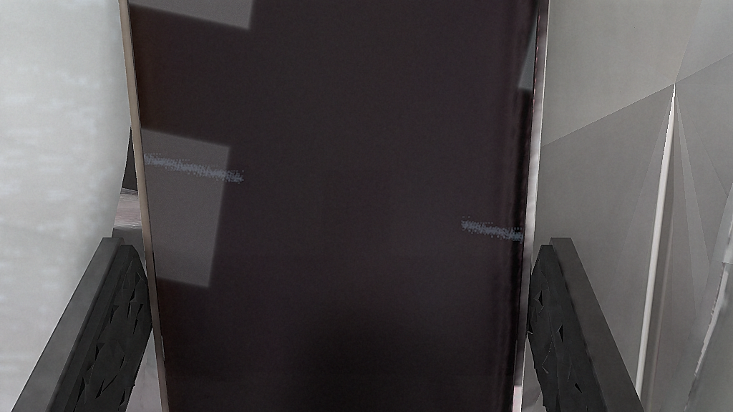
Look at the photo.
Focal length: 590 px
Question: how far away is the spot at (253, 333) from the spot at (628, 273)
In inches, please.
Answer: Around 5 in.

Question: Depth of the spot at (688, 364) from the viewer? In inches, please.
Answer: Depth: 7 in.

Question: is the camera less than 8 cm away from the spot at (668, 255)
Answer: no

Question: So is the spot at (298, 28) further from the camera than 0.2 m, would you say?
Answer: no

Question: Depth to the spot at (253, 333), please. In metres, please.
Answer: Estimated at 0.13 m.

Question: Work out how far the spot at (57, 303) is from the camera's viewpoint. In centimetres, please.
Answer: I'd say 18 cm.

